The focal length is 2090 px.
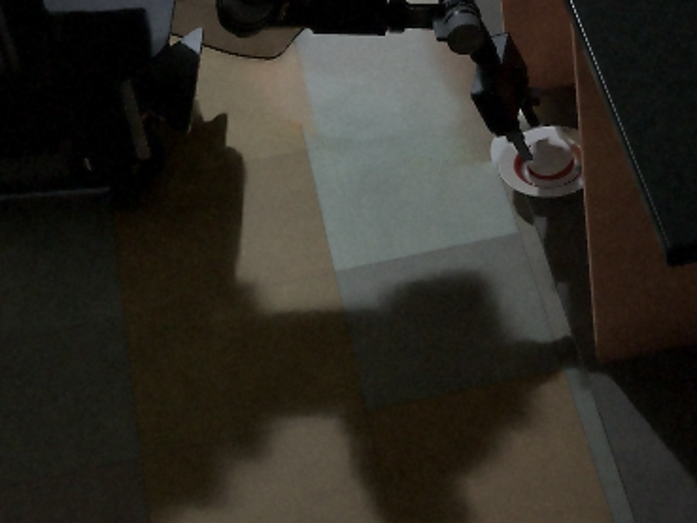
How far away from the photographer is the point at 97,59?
131.87 inches

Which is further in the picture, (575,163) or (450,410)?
(575,163)

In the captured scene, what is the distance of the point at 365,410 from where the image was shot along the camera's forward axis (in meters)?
3.17

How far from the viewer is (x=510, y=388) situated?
3165 mm

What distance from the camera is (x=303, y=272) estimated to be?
3399mm

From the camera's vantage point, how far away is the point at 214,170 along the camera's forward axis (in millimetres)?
3605

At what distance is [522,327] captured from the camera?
325.0cm

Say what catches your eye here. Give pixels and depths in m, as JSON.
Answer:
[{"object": "small white bowl", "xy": [560, 168], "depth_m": 3.407}]

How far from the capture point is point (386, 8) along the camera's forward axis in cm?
316.2

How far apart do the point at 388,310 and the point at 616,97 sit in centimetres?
102.4

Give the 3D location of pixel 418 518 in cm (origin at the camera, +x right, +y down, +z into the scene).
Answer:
(10.1, 37.0, 301.4)

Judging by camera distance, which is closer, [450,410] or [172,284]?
[450,410]

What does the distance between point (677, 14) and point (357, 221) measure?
3.647ft

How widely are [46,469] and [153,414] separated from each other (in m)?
0.19

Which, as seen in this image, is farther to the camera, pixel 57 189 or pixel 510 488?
pixel 57 189

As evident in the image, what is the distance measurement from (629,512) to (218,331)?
2.444 feet

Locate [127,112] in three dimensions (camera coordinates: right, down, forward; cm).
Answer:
(-35.8, -24.2, 337.7)

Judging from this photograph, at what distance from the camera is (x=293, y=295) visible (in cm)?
336.5
